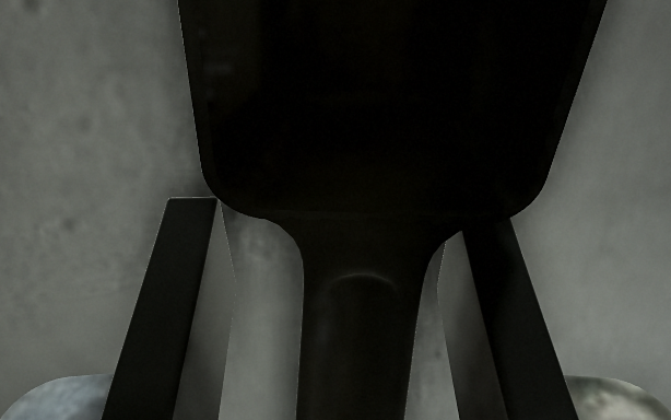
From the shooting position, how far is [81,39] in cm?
8.4

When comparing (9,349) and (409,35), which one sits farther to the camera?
(9,349)

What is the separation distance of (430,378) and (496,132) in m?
0.06

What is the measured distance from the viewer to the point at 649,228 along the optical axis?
0.330ft

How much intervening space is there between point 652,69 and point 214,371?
7.7 centimetres

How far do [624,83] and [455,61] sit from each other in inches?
1.08

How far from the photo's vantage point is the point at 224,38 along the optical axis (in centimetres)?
6.4

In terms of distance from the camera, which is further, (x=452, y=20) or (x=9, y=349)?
(x=9, y=349)

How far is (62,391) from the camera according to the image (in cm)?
6.2

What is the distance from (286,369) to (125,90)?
6.3 cm

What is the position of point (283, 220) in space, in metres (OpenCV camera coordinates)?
(-0.007, 0.001, 0.075)

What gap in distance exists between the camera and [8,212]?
0.10 meters

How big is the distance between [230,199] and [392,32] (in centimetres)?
3.2

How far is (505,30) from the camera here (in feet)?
0.23

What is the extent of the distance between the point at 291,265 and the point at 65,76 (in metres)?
0.05

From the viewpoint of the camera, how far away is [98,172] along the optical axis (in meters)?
0.10

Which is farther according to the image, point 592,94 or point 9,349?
point 9,349

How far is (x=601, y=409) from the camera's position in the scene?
6.0cm

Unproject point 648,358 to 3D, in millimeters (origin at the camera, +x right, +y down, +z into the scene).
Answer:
(63, 30, 116)

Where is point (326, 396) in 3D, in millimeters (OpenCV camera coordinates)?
(-2, 34, 106)

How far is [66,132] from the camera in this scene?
92 mm
